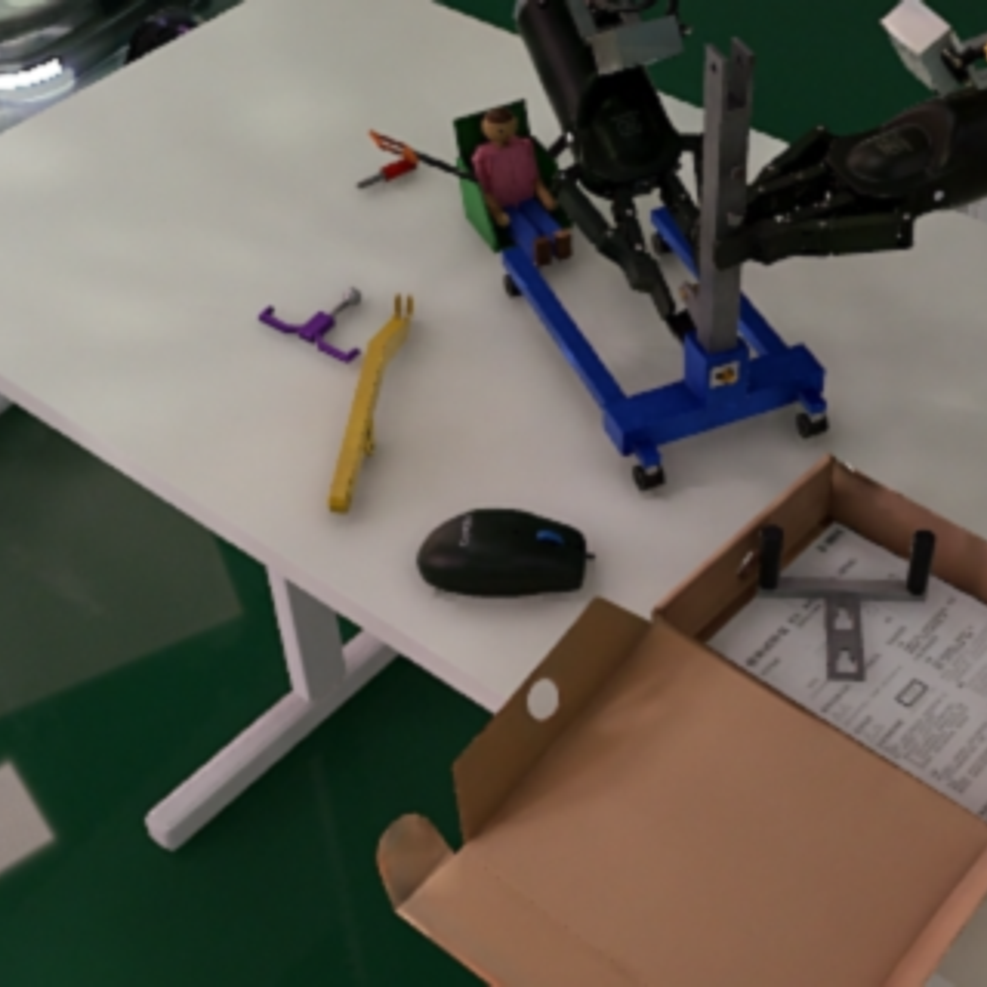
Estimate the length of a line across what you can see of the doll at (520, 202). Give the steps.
Actual span ≈ 12.7 cm
Endpoints: (484, 115), (547, 265)
Span in the image = √((547 − 484)² + (265 − 115)²) = 163 px
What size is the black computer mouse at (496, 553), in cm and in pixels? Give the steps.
Actual span ≈ 11.3 cm
Endpoints: (416, 553), (594, 553)
Span in the image = 594 − 416 = 178 px
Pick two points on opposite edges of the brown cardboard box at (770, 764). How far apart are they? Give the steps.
Actual span ≈ 26.7 cm
Endpoints: (584, 611), (966, 925)
Span in the image = √((966 − 584)² + (925 − 611)²) = 494 px
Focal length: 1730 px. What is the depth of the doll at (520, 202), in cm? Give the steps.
Depth = focal length × actual span ÷ span in the image = 1730 × 12.7 ÷ 163 = 134.8 cm
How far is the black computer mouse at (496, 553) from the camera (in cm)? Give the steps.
Depth = focal length × actual span ÷ span in the image = 1730 × 11.3 ÷ 178 = 109.8 cm
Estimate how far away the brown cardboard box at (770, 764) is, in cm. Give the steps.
Depth = focal length × actual span ÷ span in the image = 1730 × 26.7 ÷ 494 = 93.5 cm
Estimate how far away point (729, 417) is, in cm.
116.5
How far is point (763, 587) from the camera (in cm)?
107.0
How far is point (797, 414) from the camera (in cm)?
118.5
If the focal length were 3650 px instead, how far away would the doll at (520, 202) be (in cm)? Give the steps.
Depth = focal length × actual span ÷ span in the image = 3650 × 12.7 ÷ 163 = 284.4 cm
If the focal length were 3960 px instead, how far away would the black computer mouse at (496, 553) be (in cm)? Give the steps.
Depth = focal length × actual span ÷ span in the image = 3960 × 11.3 ÷ 178 = 251.4 cm
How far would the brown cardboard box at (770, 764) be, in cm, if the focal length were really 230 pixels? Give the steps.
Depth = focal length × actual span ÷ span in the image = 230 × 26.7 ÷ 494 = 12.4 cm
